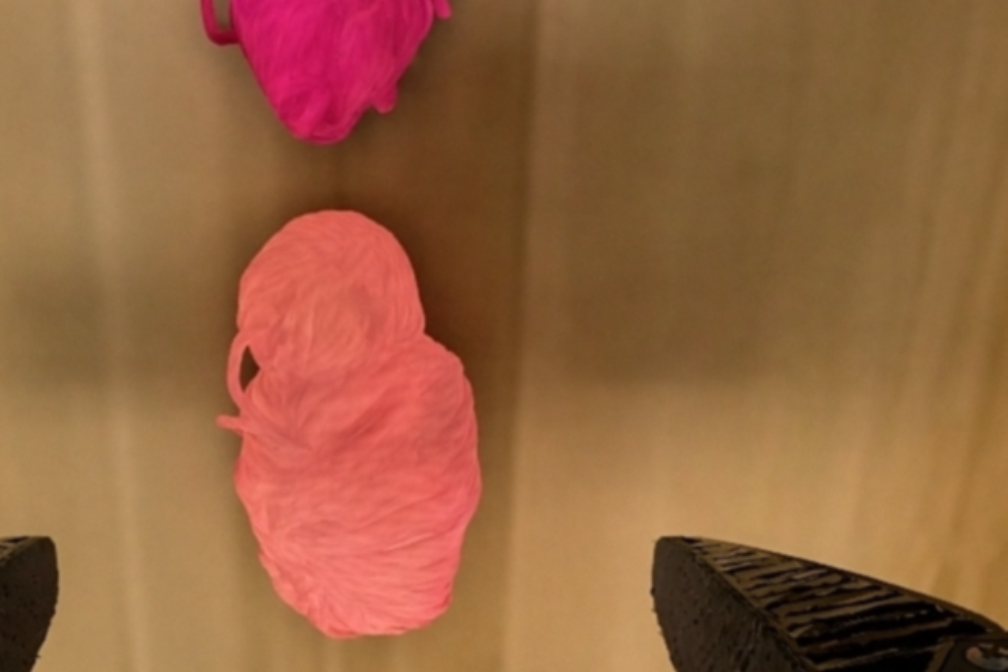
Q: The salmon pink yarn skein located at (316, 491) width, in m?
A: 0.049m
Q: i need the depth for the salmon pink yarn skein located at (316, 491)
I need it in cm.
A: 23.8cm
